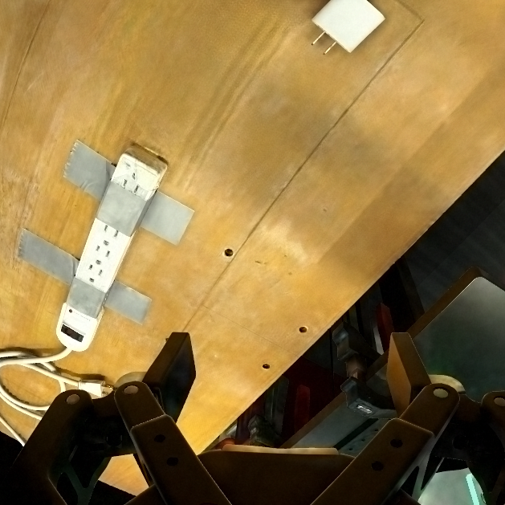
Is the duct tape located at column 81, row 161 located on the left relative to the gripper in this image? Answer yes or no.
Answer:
Yes
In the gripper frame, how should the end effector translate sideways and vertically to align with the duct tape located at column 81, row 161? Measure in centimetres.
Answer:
Left: 22.6 centimetres / up: 7.4 centimetres
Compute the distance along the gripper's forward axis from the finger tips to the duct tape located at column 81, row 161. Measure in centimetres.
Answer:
22.9 centimetres
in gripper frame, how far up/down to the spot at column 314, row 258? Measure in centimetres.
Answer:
Down: 4.7 centimetres
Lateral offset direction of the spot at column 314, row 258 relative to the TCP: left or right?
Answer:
Right
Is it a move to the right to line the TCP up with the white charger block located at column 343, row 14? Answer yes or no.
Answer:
Yes
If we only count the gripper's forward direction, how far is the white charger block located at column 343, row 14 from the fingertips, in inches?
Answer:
7.0 inches
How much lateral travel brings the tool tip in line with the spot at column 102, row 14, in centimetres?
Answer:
Left: 17.9 centimetres
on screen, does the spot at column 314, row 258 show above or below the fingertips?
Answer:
Above
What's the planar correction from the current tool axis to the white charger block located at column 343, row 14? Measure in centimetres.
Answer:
Right: 3.3 centimetres / up: 18.3 centimetres
